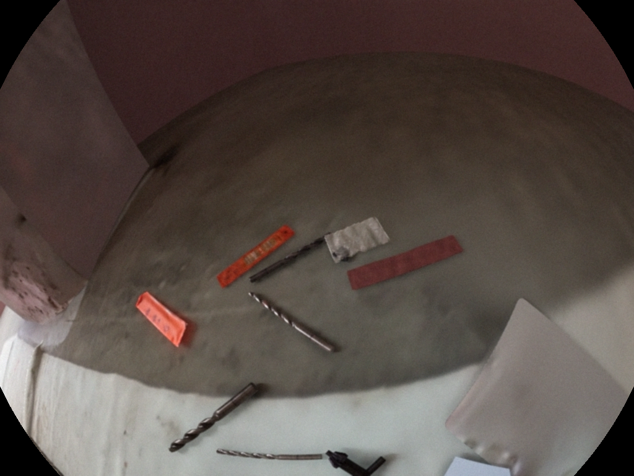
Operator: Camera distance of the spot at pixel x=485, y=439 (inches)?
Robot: 4
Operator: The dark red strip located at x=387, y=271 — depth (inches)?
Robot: 9
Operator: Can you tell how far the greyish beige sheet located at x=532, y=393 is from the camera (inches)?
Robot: 4
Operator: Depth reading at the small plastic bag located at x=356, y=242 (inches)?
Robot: 10
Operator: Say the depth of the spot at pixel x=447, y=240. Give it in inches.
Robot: 9
